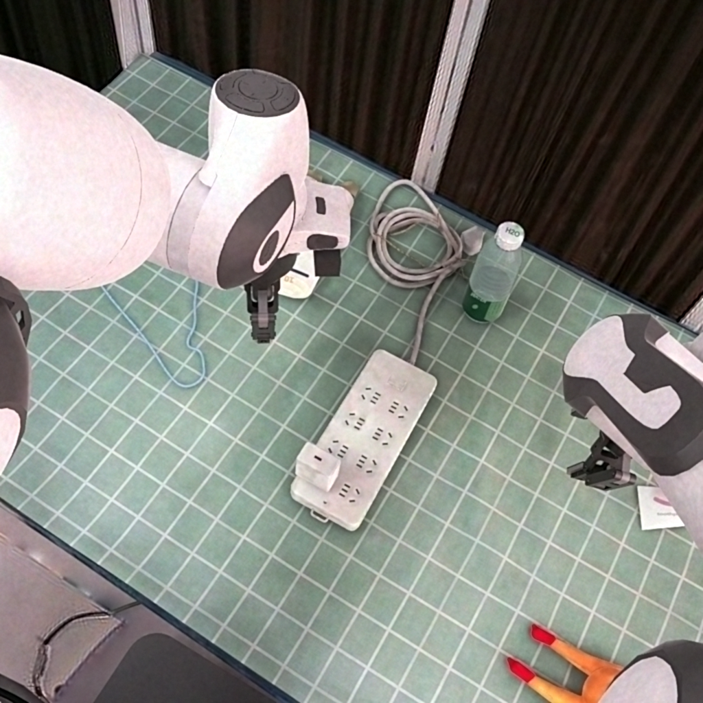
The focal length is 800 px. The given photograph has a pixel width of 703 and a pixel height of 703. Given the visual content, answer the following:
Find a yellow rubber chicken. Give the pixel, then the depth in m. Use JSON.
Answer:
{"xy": [601, 673], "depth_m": 0.839}

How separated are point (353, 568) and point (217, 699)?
0.555 m

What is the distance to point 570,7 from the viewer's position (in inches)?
41.62

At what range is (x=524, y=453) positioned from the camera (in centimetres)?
100.6

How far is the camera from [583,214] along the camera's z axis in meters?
1.301

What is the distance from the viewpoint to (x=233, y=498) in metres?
0.942

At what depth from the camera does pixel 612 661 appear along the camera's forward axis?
89.0cm

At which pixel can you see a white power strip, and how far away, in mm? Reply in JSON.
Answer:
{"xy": [382, 429], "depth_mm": 971}

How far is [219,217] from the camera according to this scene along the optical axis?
620 mm

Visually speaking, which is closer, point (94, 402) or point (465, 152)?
point (94, 402)

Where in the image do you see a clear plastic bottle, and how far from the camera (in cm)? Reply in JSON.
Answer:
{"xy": [491, 268], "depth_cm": 99.3}

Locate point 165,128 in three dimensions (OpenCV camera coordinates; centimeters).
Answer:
(-28.3, -34.0, 121.8)

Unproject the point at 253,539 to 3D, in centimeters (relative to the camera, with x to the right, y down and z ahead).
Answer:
(-11.3, 21.7, 92.0)

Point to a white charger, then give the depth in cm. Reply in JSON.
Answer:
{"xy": [314, 463], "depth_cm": 88.8}

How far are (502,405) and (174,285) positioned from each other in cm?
46.6

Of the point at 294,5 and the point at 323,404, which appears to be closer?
the point at 323,404

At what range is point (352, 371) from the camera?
3.413 feet

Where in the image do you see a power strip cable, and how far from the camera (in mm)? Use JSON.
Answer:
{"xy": [425, 308], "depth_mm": 1091}

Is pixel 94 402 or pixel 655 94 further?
pixel 655 94

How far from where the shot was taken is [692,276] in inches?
49.56

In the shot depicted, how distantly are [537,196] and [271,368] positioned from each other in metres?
0.584

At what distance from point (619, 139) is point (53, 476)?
2.936 feet
